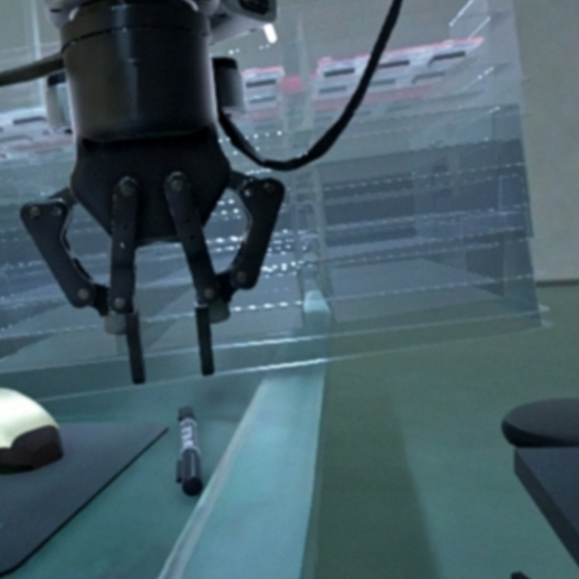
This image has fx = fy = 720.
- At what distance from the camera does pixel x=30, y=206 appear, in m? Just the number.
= 0.356
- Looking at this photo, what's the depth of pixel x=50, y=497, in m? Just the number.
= 0.319
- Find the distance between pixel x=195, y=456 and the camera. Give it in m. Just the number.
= 0.346
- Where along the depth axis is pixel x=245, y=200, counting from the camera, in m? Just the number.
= 0.375
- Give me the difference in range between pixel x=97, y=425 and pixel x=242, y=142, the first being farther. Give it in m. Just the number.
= 0.061
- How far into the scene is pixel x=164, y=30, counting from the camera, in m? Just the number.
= 0.341
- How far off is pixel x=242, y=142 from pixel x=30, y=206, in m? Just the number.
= 0.114
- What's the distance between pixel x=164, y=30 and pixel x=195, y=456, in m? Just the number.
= 0.203
